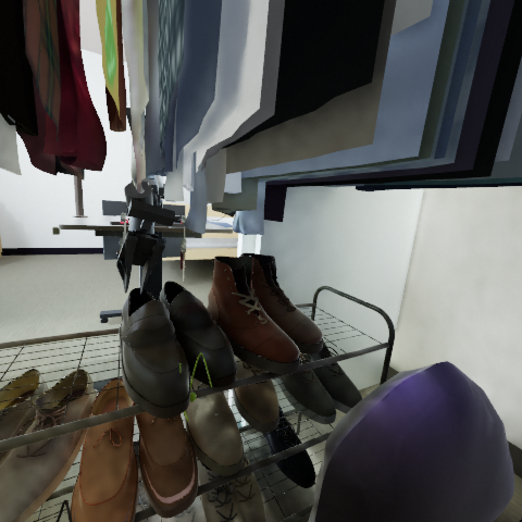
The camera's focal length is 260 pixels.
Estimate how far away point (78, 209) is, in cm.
117.1
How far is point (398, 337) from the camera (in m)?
1.245
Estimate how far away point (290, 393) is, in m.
0.720
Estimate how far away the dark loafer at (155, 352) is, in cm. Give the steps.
Real size ≈ 11.0 cm
Endpoints: (120, 356), (183, 350)
Apparent size = √((183 - 120)² + (356 - 350)²) = 63 px
Distance = focal length · real size / apparent size = 260 · 11.0 / 63 = 45.4 cm
